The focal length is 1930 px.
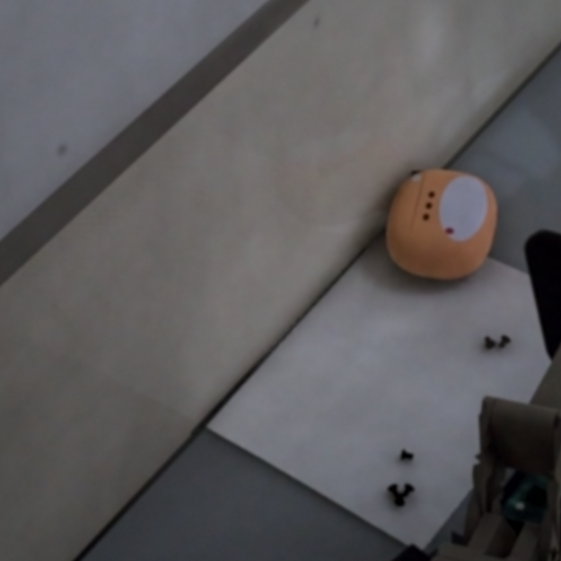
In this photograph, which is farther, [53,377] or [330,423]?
[330,423]

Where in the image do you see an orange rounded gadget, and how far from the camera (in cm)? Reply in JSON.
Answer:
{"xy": [450, 234], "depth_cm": 95.5}

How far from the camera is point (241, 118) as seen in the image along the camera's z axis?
0.841m

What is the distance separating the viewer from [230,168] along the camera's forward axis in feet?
2.792

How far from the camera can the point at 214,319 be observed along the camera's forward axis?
35.17 inches

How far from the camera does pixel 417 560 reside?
68.1 centimetres

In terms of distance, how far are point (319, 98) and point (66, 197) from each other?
171 millimetres

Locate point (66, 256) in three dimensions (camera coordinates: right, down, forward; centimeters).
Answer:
(-8.6, -1.0, 77.4)

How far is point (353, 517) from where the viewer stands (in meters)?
0.883

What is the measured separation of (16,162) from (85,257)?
6.6 cm

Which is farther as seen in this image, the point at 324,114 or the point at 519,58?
the point at 519,58

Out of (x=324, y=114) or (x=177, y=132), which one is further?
(x=324, y=114)

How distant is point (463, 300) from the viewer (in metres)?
0.965

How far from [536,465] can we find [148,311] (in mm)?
243

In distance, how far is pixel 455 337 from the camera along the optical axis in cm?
94.9

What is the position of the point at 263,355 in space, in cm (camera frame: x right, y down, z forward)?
(-0.8, 3.7, 94.8)

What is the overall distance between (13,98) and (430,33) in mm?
303

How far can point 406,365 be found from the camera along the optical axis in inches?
36.94
